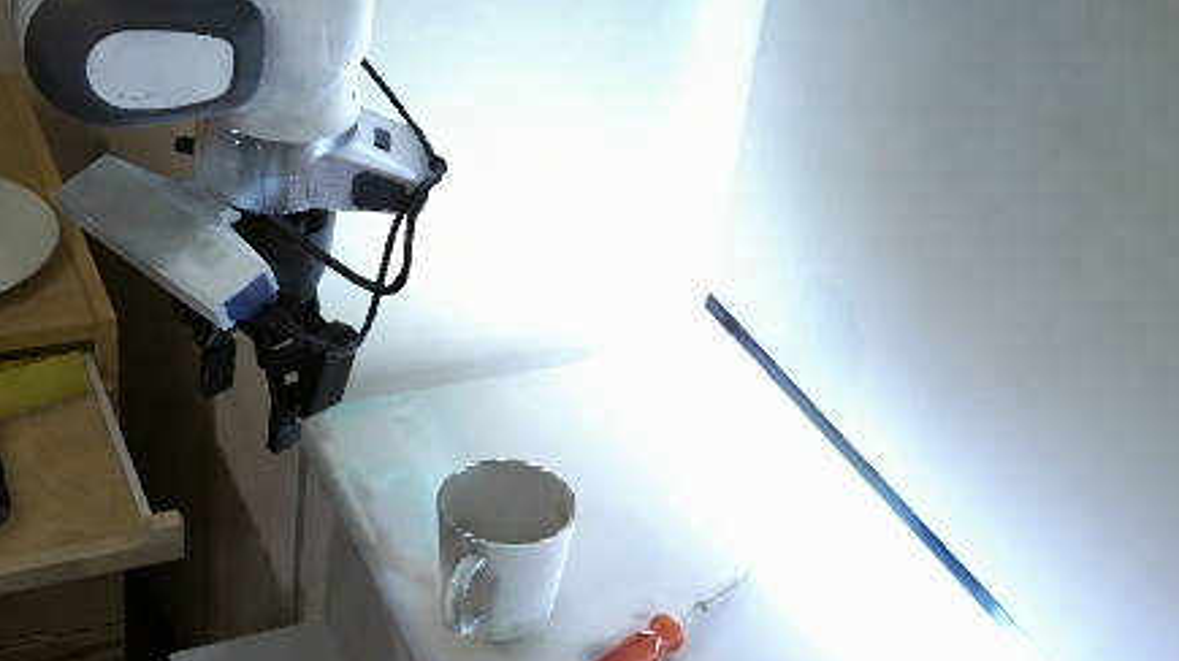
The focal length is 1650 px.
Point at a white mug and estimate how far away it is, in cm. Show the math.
Pixel: (500, 594)
Edges: (506, 461), (506, 644)
Apparent size = 644 - 461 = 183 px
Actual size ≈ 12.7 cm
Depth = focal length * actual size / apparent size = 1650 * 12.7 / 183 = 114.5 cm
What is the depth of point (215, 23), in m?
0.804
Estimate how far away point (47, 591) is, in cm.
158.9
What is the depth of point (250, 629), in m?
1.625
